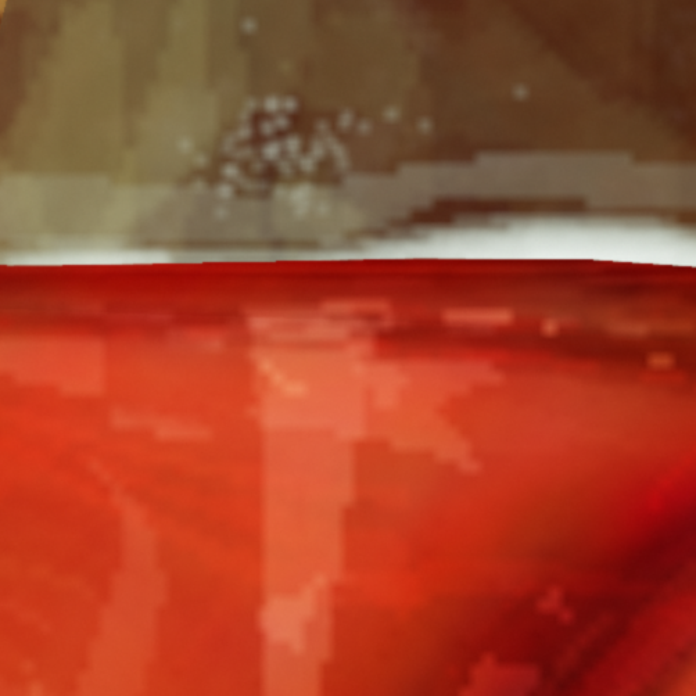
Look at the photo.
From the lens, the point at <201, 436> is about 3 centimeters away.
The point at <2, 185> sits 16 centimeters from the camera.
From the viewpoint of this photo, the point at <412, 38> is 15 centimeters away.
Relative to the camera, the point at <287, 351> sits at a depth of 3 centimeters.
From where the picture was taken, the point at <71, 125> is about 15 centimeters away.
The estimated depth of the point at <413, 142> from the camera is 15 centimeters.
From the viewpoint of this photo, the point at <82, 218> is 15 centimeters away.
